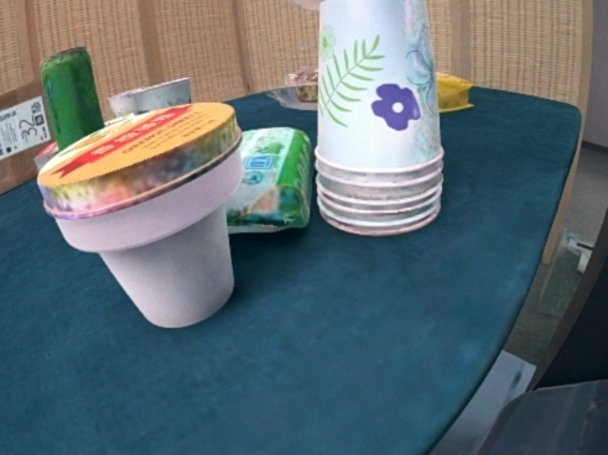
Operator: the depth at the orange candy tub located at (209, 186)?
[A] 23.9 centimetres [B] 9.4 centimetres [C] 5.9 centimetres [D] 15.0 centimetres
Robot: B
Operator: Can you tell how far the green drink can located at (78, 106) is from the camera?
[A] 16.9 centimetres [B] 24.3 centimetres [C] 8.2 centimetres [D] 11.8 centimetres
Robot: B
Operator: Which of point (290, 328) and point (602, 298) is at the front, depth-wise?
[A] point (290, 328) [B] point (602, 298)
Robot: A
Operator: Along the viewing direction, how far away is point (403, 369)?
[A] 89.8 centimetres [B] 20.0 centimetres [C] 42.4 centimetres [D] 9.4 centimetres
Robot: D
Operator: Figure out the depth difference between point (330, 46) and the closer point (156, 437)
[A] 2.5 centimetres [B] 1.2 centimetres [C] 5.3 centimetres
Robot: C
